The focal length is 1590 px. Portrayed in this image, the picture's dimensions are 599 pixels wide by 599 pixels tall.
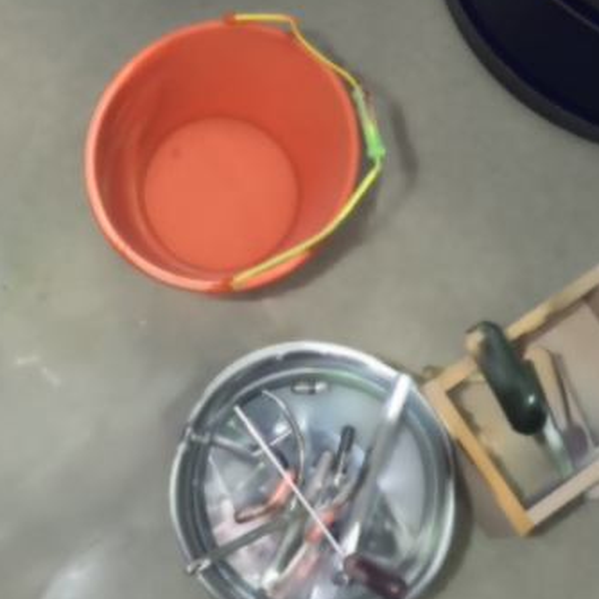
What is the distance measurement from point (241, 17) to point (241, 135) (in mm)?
225

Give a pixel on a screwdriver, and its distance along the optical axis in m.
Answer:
(357, 571), 1.693 m

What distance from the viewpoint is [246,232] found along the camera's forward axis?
6.316ft

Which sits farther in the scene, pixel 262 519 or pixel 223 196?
pixel 223 196

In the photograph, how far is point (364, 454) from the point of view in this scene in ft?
5.858

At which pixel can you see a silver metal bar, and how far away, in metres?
(393, 413), 1.722 metres

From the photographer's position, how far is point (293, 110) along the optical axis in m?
1.865

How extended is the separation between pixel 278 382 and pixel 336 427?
81 mm

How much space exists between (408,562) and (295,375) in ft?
0.763

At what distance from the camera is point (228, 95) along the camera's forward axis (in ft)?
6.229

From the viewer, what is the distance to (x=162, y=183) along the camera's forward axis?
6.326 feet

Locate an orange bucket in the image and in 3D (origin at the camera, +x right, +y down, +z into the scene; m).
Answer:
(234, 192), at (-0.080, -0.130, 1.933)

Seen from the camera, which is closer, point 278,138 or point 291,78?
point 291,78

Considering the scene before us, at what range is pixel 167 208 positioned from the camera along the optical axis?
192.3 centimetres

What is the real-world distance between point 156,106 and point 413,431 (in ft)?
1.569

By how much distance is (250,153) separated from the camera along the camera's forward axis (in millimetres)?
1943

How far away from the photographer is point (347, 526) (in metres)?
1.735

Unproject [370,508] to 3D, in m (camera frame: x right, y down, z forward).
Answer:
(0.077, 0.227, 1.774)

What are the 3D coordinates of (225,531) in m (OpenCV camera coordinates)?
(-0.082, 0.252, 1.759)
